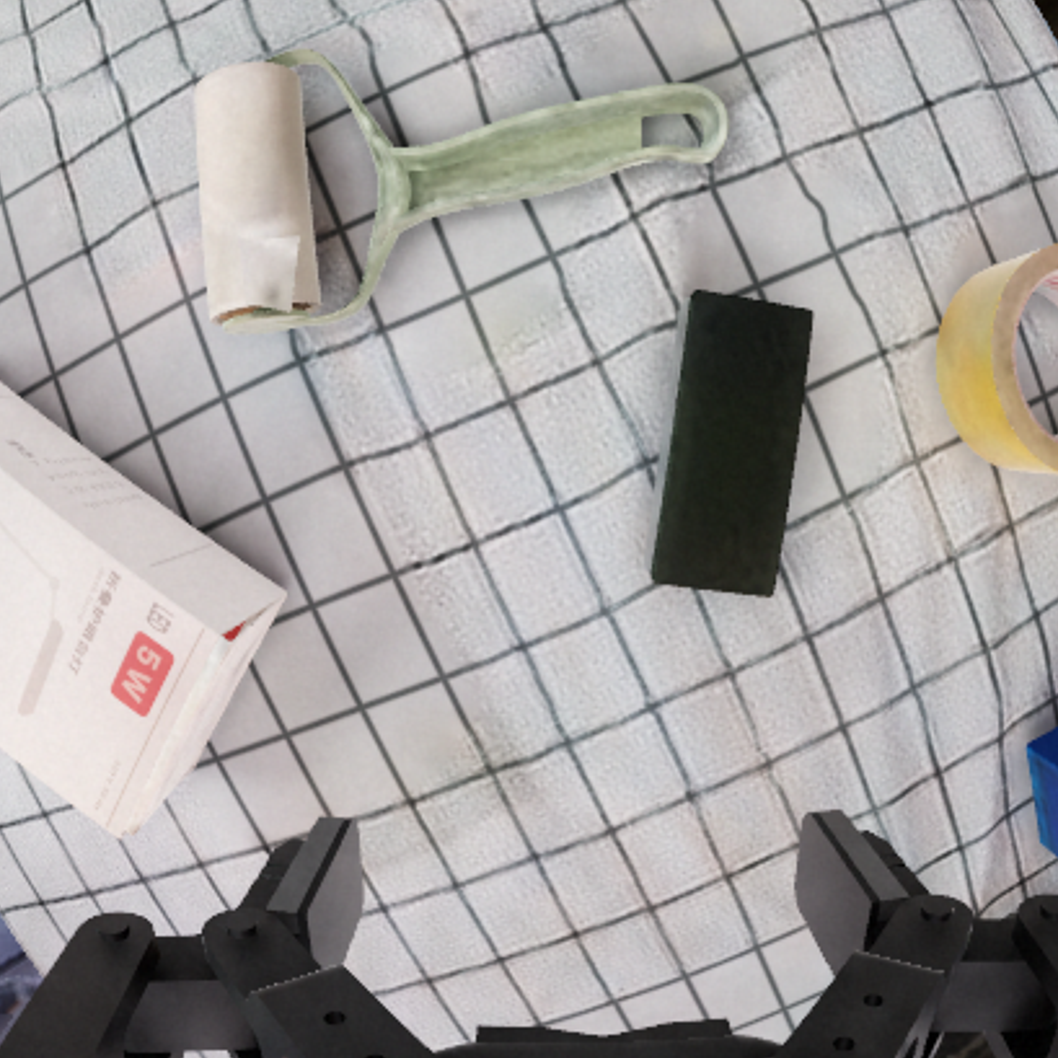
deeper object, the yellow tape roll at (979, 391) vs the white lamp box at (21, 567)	the yellow tape roll
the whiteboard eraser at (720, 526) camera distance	29.8 cm
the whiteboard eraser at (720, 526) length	10.9 cm
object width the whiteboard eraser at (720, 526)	5.1 cm
